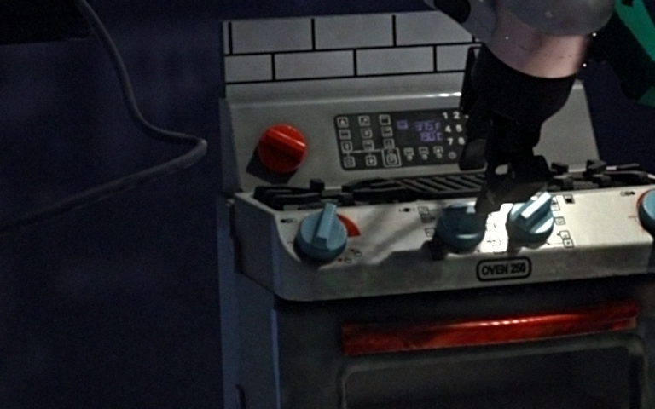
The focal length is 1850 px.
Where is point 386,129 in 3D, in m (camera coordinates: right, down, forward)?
(0.055, -0.071, 1.733)

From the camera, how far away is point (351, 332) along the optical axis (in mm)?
1514

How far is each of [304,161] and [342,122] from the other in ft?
0.182

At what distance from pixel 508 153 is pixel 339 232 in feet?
0.524

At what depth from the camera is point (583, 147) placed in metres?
1.771

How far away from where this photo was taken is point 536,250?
1.531m

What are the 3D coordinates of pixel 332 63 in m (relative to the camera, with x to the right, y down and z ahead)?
(0.004, -0.133, 1.749)

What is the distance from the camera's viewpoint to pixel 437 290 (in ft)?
5.076

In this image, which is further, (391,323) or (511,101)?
(391,323)

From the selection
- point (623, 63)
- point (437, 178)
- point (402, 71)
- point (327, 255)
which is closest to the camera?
point (623, 63)

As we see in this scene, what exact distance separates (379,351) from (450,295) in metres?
0.079

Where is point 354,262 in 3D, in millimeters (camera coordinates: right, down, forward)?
(22, 47, 1493)

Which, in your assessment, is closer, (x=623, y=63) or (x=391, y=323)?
(x=623, y=63)

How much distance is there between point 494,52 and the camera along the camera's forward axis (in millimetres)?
1333

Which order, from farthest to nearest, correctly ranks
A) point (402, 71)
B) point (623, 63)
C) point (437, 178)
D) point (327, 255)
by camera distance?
point (402, 71), point (437, 178), point (327, 255), point (623, 63)

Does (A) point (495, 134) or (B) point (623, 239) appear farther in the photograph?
(B) point (623, 239)

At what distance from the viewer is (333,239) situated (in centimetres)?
149.1

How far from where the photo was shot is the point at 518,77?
1.340m

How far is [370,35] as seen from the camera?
1.756 m

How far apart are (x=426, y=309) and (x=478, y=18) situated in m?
0.309

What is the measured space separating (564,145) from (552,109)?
401mm

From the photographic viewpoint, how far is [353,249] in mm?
1502

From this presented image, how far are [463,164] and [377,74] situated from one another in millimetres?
285
